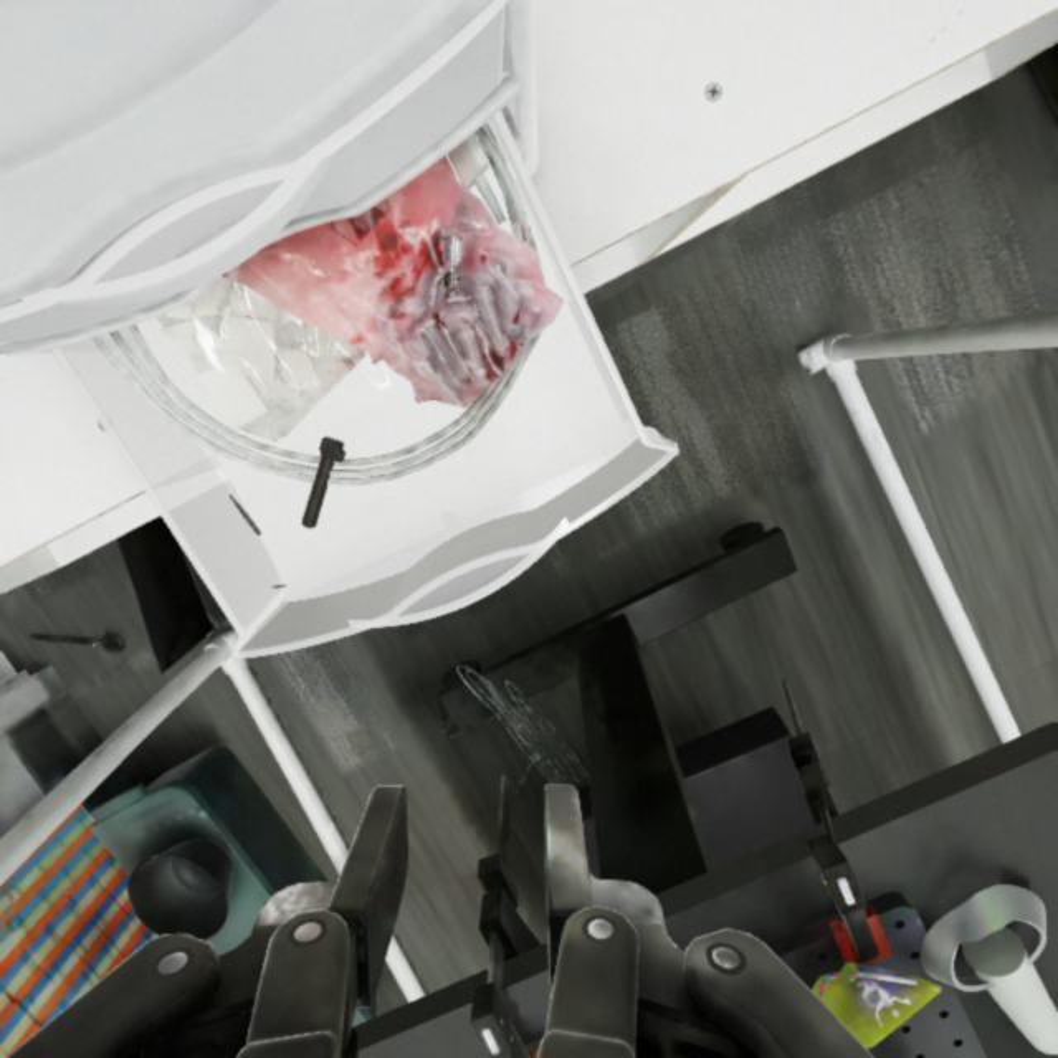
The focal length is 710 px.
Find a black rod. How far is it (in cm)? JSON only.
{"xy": [331, 455], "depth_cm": 26.0}
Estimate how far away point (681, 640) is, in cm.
124.6
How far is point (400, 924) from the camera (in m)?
1.398
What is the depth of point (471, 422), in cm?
25.9
